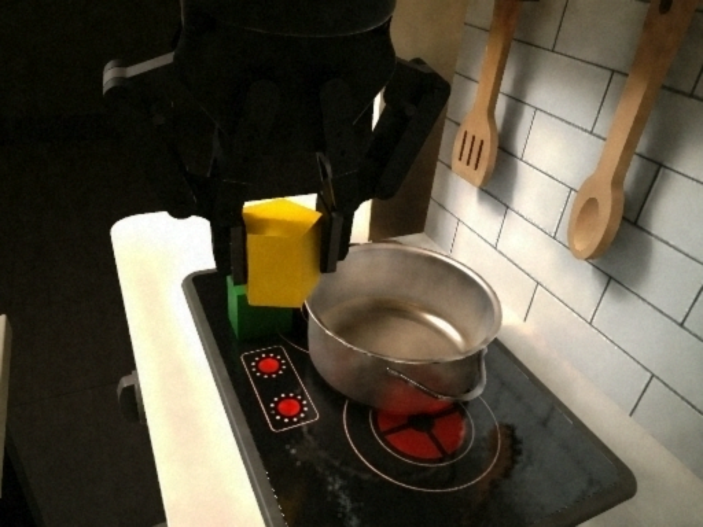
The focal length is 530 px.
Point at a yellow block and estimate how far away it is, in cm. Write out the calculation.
Pixel: (279, 244)
Edge pixels: (282, 197), (282, 307)
Size in the image = 307 - 197 = 110 px
True size ≈ 5.4 cm
Distance = focal length · true size / size in the image = 530 · 5.4 / 110 = 26.0 cm
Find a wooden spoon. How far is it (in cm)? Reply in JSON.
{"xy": [662, 28], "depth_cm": 25.1}
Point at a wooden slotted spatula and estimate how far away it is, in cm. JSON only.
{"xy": [481, 150], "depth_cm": 38.6}
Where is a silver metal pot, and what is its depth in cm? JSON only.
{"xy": [422, 332], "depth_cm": 37.6}
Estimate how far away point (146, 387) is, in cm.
31.6
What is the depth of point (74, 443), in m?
0.918
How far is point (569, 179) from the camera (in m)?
0.345
